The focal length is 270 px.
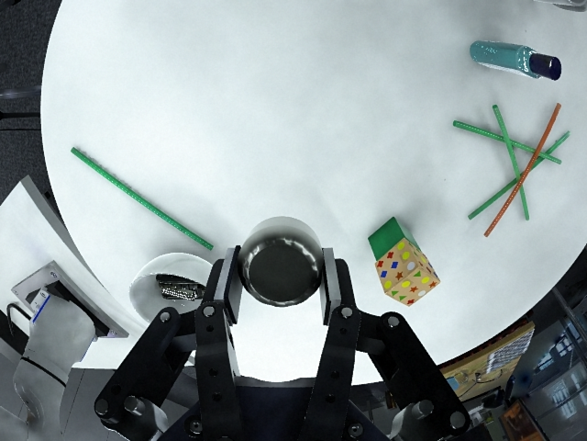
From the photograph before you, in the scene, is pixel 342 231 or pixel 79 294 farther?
pixel 79 294

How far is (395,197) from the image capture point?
34.6 cm

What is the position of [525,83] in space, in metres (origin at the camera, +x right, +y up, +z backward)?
(0.315, 0.187, -0.245)

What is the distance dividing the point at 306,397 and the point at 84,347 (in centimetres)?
63.0

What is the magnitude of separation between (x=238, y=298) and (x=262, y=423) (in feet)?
0.225

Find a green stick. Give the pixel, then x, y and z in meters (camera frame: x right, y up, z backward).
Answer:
[91,164], at (-0.268, 0.074, -0.289)

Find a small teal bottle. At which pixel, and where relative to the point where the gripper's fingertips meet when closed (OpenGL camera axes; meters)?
(492, 50), offset (0.213, 0.195, -0.044)

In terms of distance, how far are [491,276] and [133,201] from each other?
659 millimetres

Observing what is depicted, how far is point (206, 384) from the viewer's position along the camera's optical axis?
0.075 metres

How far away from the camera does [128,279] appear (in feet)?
1.383

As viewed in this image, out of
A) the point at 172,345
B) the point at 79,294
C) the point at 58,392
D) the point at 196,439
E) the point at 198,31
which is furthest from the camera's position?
the point at 79,294

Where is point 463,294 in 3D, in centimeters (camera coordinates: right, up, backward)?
(35.6, -15.5, -48.3)

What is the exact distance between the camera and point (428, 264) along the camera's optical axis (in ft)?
1.029

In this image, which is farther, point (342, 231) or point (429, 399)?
point (342, 231)

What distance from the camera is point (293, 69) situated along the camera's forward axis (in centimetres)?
25.3

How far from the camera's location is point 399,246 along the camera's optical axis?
31.9cm

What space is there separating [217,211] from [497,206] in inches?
16.95

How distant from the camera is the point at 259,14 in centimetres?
21.7

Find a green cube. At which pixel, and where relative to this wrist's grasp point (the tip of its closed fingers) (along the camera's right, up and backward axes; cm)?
(386,236), offset (13.0, -0.2, -20.1)

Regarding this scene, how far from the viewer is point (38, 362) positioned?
0.988 feet
